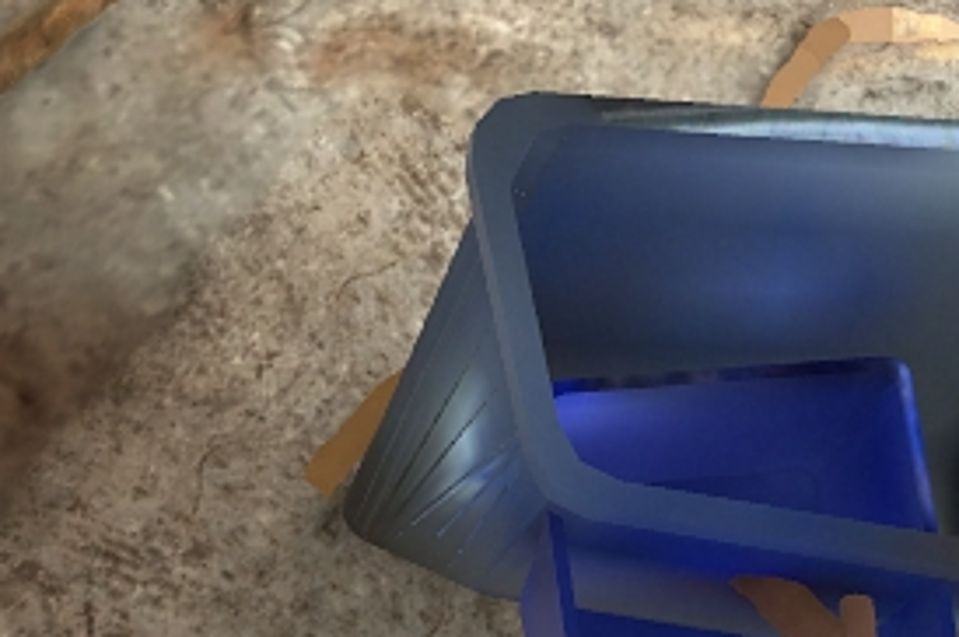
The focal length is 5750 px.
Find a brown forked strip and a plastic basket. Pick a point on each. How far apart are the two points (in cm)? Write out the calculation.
Brown forked strip: at (799, 621), depth ≈ 383.4 cm
Plastic basket: at (771, 243), depth ≈ 386.7 cm
Difference across the image ≈ 25.5 cm
Depth difference = 386.7 − 383.4 = 3.3 cm
Total distance = √(difference across the image² + depth difference²) = √(25.5² + 3.3²) = 25.7 cm
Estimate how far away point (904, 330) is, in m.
3.942
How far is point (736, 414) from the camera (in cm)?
388.6
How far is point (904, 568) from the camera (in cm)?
375.2
